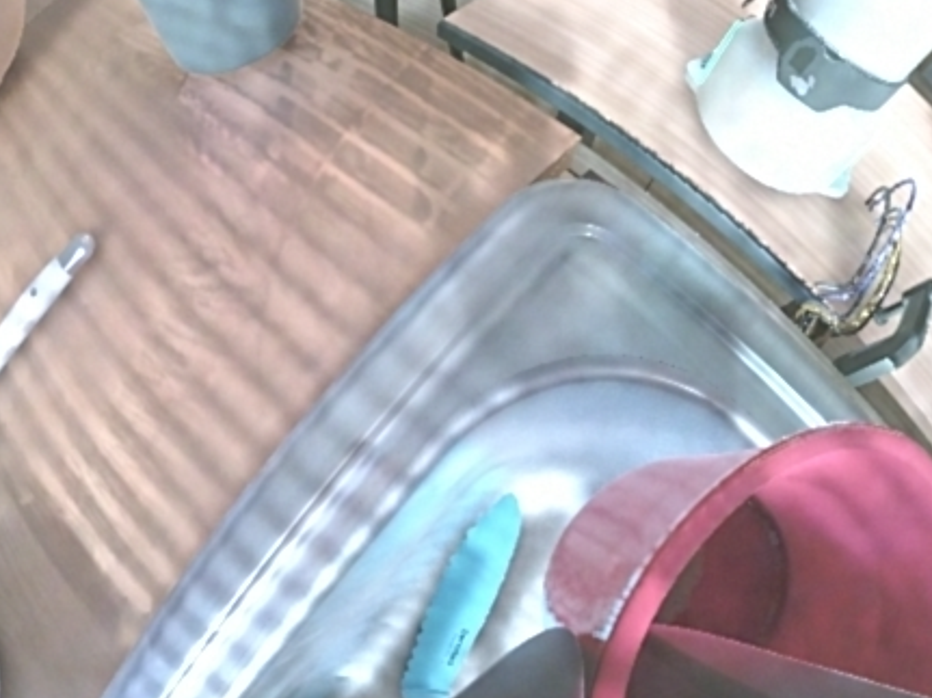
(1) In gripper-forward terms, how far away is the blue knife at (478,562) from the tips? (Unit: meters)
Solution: 0.245m.
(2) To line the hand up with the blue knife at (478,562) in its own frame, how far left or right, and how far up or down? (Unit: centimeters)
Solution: 3.9cm left / 2.3cm down.
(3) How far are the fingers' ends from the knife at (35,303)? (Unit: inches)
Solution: 9.9in.
